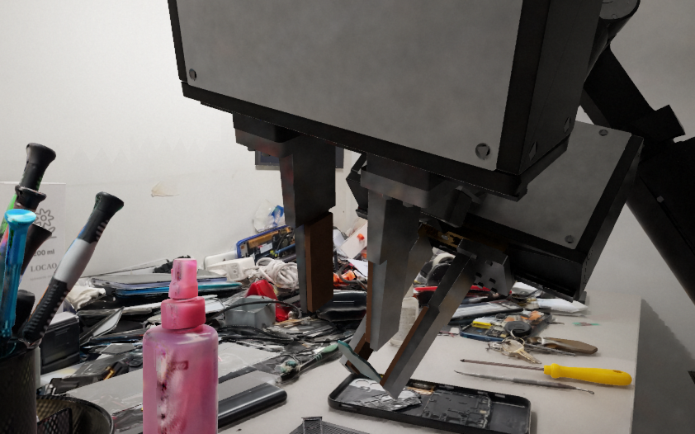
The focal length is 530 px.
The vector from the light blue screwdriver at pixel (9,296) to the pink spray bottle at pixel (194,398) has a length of 123 millimeters.
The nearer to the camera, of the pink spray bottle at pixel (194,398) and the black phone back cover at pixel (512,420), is the pink spray bottle.
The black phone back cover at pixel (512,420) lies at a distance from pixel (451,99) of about 387 millimeters.
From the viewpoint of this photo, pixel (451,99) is 138 millimeters away.
